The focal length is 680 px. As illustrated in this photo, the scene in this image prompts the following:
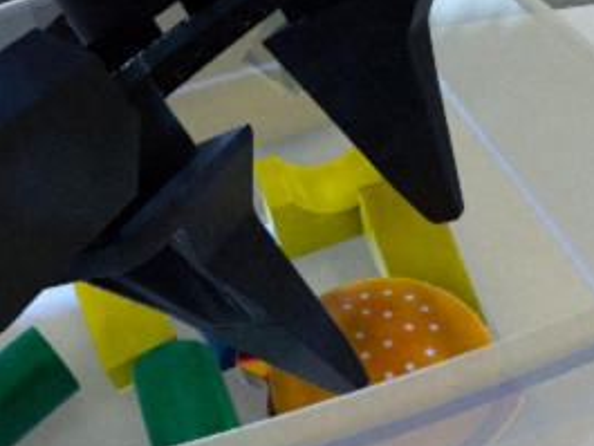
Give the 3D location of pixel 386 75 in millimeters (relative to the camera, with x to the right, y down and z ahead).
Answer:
(23, -39, 177)

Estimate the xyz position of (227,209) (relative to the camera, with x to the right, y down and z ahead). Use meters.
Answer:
(-0.012, -0.002, 0.113)

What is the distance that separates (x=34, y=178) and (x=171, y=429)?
0.13 meters

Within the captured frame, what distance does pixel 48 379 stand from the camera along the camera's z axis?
22.2cm

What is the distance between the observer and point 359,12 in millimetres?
171

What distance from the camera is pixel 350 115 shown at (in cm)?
19.1

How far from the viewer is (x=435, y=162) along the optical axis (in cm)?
18.2

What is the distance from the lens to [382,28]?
0.558 feet

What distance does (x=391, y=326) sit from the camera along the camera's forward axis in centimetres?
20.1

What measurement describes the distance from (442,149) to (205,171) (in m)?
0.10

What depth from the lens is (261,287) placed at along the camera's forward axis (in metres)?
0.13

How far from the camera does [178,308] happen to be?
142mm

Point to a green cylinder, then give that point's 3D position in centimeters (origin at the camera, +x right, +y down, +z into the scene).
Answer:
(23, 377), at (-9.4, 5.2, 21.8)

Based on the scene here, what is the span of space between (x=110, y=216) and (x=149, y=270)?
2.03 inches
